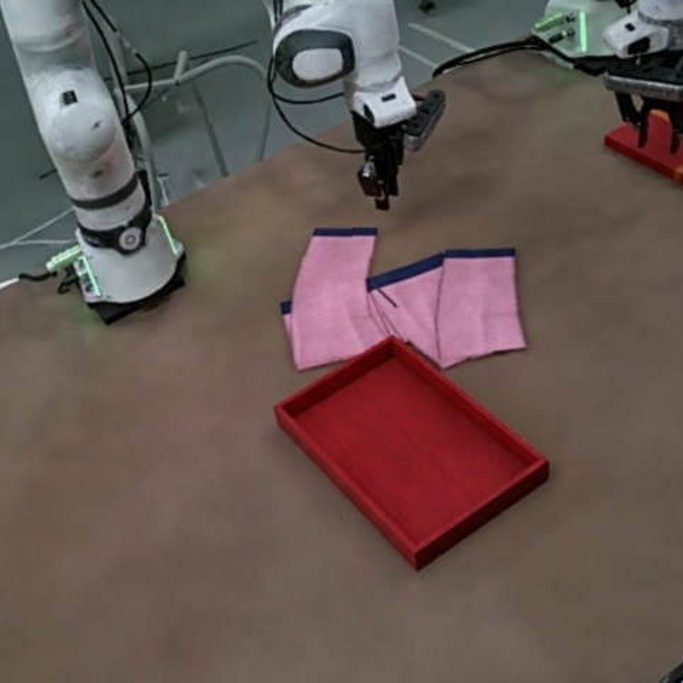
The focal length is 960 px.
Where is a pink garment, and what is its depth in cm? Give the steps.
Location: (447, 289)
Endpoints: (291, 298), (516, 296)
Apparent size = sqrt((516 - 291)^2 + (298 - 296)^2) = 225 px
Actual size ≈ 34.6 cm
Distance = focal length * actual size / apparent size = 960 * 34.6 / 225 = 147.6 cm
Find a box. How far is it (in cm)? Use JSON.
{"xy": [440, 457], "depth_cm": 124.6}
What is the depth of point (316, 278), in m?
1.556
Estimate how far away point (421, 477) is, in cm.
122.8
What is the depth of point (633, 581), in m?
1.074
